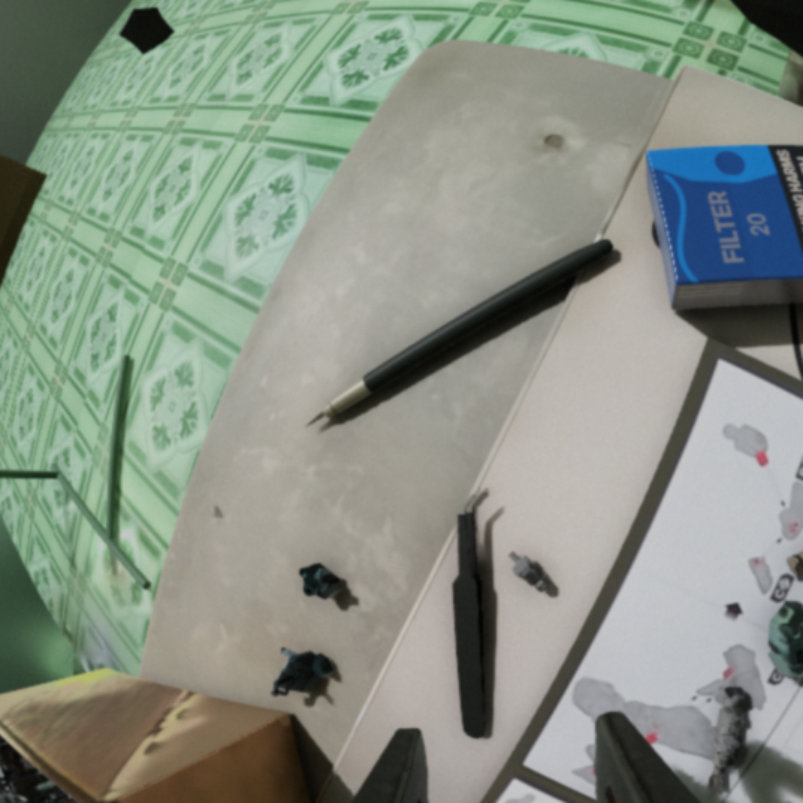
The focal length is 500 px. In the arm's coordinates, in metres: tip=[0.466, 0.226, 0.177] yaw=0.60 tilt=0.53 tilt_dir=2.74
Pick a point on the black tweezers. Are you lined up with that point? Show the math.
Black tweezers: at (473, 594)
Where the gripper would land: (568, 626)
Gap right in the image ≈ -0.033 m
Gap up in the image ≈ 0.013 m
Image right, in the arm's axes = (cos(yaw), sin(yaw)) = (cos(0.60), sin(0.60)) = (0.825, 0.565)
Image up, in the arm's axes = (-sin(yaw), cos(yaw)) = (-0.565, 0.825)
Move = gap right × image right + gap up × image up = -0.033 × (0.825, 0.565) + 0.013 × (-0.565, 0.825) = (-0.035, -0.008) m
Goal = tip + move = (0.466, 0.226) + (-0.035, -0.008) = (0.431, 0.218) m
Distance to move = √((-0.035)² + (-0.008)²) = 0.036 m
Lined up (within 0.02 m)? 0.036 ≥ 0.02, so no
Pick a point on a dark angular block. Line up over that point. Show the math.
Dark angular block: at (299, 681)
Where the gripper would land: (568, 626)
Gap right in the image ≈ -0.121 m
Gap up in the image ≈ -0.033 m
Image right, in the arm's axes = (cos(yaw), sin(yaw)) = (cos(0.60), sin(0.60)) = (0.825, 0.565)
Image up, in the arm's axes = (-sin(yaw), cos(yaw)) = (-0.565, 0.825)
Move = gap right × image right + gap up × image up = -0.121 × (0.825, 0.565) + (-0.033) × (-0.565, 0.825) = (-0.081, -0.096) m
Goal = tip + move = (0.466, 0.226) + (-0.081, -0.096) = (0.385, 0.130) m
Distance to move = √((-0.081)² + (-0.096)²) = 0.126 m
Already lined up (within 0.02 m)? 0.126 ≥ 0.02, so no
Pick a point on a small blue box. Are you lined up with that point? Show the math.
Small blue box: at (802, 219)
Where the gripper would land: (568, 626)
Gap right in the image ≈ 0.095 m
Gap up in the image ≈ 0.136 m
Image right, in the arm's axes = (cos(yaw), sin(yaw)) = (cos(0.60), sin(0.60)) = (0.825, 0.565)
Image up, in the arm's axes = (-sin(yaw), cos(yaw)) = (-0.565, 0.825)
Move = gap right × image right + gap up × image up = 0.095 × (0.825, 0.565) + 0.136 × (-0.565, 0.825) = (0.002, 0.166) m
Goal = tip + move = (0.466, 0.226) + (0.002, 0.166) = (0.468, 0.392) m
Distance to move = √(0.002² + 0.166²) = 0.166 m
Lined up (within 0.02 m)? 0.166 ≥ 0.02, so no
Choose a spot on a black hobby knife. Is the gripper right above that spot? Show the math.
Black hobby knife: at (465, 326)
Where the gripper would land: (568, 626)
Gap right in the image ≈ -0.032 m
Gap up in the image ≈ 0.114 m
Image right, in the arm's axes = (cos(yaw), sin(yaw)) = (cos(0.60), sin(0.60)) = (0.825, 0.565)
Image up, in the arm's axes = (-sin(yaw), cos(yaw)) = (-0.565, 0.825)
Move = gap right × image right + gap up × image up = -0.032 × (0.825, 0.565) + 0.114 × (-0.565, 0.825) = (-0.091, 0.076) m
Goal = tip + move = (0.466, 0.226) + (-0.091, 0.076) = (0.375, 0.302) m
Distance to move = √((-0.091)² + 0.076²) = 0.119 m
Lined up (within 0.02 m)? 0.119 ≥ 0.02, so no
